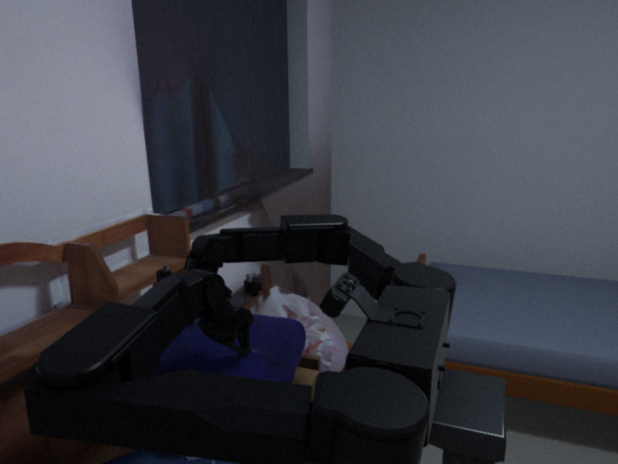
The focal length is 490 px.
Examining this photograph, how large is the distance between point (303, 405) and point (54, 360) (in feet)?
0.969

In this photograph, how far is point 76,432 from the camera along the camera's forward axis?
22.14 inches

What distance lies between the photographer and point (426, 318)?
74.2 cm

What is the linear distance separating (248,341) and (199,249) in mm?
266

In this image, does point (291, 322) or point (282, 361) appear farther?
point (291, 322)

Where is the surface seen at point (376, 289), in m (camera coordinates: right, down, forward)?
(0.138, 0.117, 0.987)

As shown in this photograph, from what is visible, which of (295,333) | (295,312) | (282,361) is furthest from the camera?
(295,312)

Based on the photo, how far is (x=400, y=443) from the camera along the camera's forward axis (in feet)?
1.685

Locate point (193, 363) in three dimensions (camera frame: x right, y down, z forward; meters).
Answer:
(-0.234, 0.267, 0.988)

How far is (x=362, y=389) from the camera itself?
570mm

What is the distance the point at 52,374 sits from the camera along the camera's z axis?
1.795ft

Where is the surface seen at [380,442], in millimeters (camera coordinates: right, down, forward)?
(75, 220, 510)

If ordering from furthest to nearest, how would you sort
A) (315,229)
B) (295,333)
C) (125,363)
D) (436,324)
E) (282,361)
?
(315,229), (295,333), (282,361), (436,324), (125,363)

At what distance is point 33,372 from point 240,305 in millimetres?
402

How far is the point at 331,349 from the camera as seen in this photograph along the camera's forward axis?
1.849 m

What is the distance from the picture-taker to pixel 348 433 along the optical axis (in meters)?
0.521

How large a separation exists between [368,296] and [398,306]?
54mm

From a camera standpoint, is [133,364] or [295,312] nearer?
[133,364]

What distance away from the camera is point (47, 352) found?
1.905 feet

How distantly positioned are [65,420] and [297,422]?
266mm

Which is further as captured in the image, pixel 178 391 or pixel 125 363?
pixel 125 363

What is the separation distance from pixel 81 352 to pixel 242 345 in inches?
16.48

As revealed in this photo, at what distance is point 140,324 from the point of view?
65.3 cm
